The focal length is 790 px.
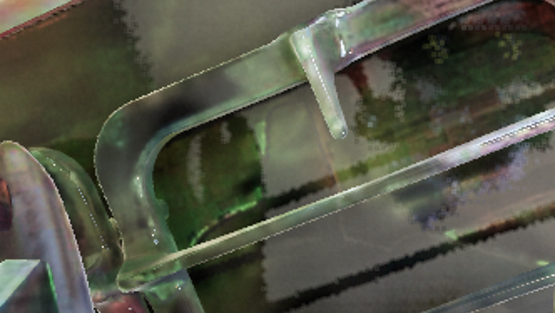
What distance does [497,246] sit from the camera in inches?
12.50

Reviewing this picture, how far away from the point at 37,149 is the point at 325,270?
129mm

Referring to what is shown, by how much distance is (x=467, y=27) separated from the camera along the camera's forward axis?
31.0 centimetres

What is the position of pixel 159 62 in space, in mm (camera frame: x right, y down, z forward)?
(-49, -39, 342)

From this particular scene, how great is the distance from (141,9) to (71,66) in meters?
0.041

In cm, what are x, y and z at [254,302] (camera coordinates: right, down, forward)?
(-1.0, 6.4, 34.6)

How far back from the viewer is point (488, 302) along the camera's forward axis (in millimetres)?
267

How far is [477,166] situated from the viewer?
0.315m

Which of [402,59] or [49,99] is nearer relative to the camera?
[402,59]

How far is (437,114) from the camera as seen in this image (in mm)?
317

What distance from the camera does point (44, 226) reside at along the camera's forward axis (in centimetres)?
23.9

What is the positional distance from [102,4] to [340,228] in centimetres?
13.8

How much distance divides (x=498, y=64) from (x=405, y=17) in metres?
0.048

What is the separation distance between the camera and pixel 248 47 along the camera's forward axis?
332 millimetres

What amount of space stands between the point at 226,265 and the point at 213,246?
6.0 cm

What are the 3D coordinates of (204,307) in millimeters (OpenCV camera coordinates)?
(-32, 67, 352)

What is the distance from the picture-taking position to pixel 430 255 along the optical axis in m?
0.325

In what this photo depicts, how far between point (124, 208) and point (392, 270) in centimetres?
11.3

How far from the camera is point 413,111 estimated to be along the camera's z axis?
0.319 meters
